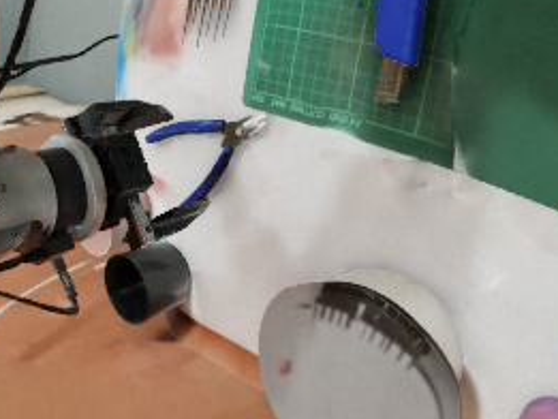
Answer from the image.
distance the black cup near column 165, row 285 to the blue utility knife near column 394, row 33 ... 289 millimeters
measured distance the spot at column 180, row 291 to the spot at column 362, row 88 ... 251 millimeters
the black cup near column 165, row 285 depth (from camera) ... 473 millimeters
camera depth of the blue utility knife near column 394, row 33 ... 308 millimeters
direct distance the spot at column 439, row 381–the spot at column 281, row 407 ... 137 millimeters
